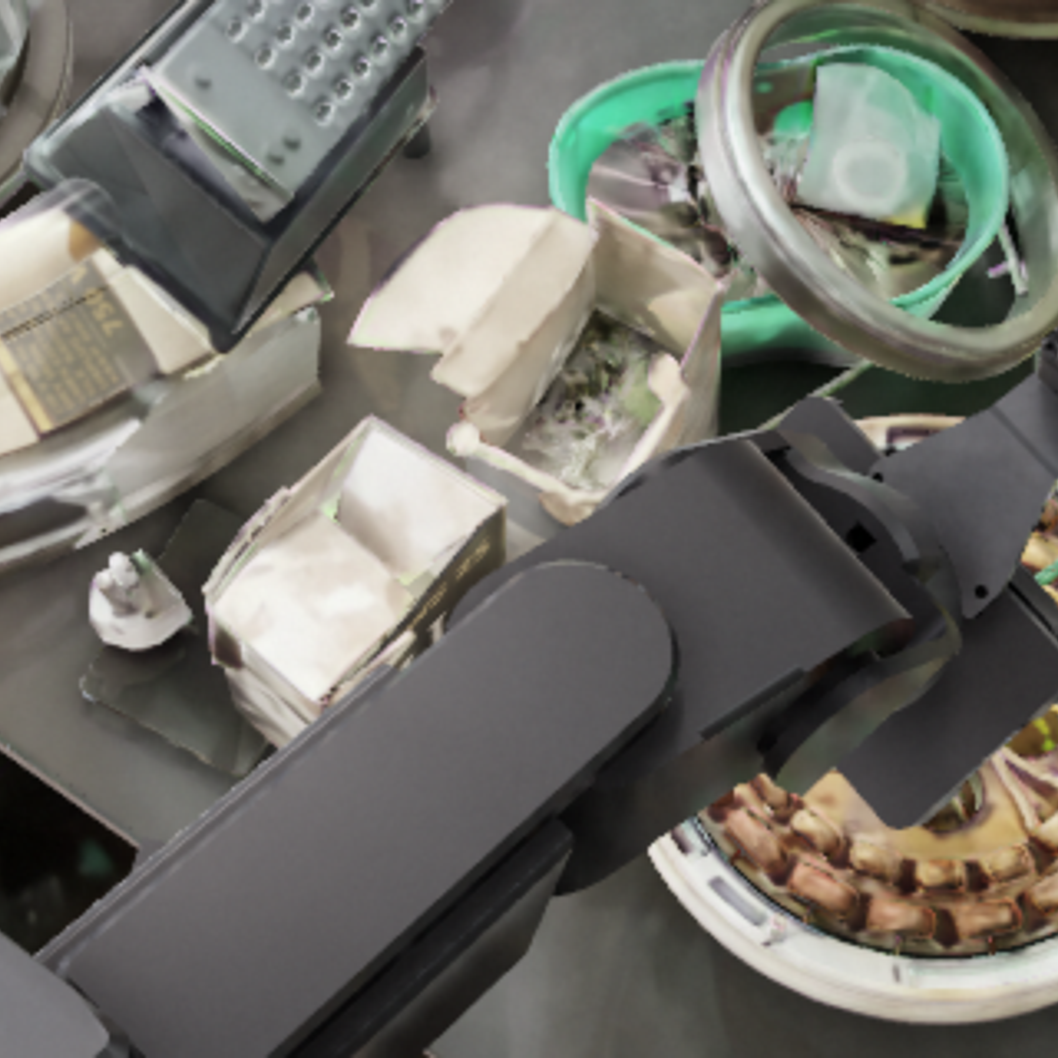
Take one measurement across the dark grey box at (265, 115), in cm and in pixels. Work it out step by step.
Physical span: about 9.5 cm
Endpoints: (164, 16), (355, 204)
Apparent span = sqrt((355 - 164)^2 + (204 - 16)^2) = 268 px
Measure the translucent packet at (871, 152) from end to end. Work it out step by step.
Physical span: about 5.1 cm
Endpoints: (860, 217), (886, 73)
Apparent span = sqrt((886 - 860)^2 + (217 - 73)^2) = 146 px
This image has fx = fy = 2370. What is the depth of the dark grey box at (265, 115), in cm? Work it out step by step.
Distance = focal length * physical span / apparent span = 2370 * 9.5 / 268 = 84.0 cm
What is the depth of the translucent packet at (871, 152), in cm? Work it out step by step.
Distance = focal length * physical span / apparent span = 2370 * 5.1 / 146 = 82.8 cm
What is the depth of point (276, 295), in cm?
82.5
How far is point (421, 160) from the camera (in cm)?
92.1
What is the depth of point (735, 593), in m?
0.522
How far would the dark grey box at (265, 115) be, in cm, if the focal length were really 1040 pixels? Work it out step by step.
Distance = focal length * physical span / apparent span = 1040 * 9.5 / 268 = 36.9 cm
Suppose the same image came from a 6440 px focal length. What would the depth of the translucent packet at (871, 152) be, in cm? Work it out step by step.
Distance = focal length * physical span / apparent span = 6440 * 5.1 / 146 = 225.0 cm
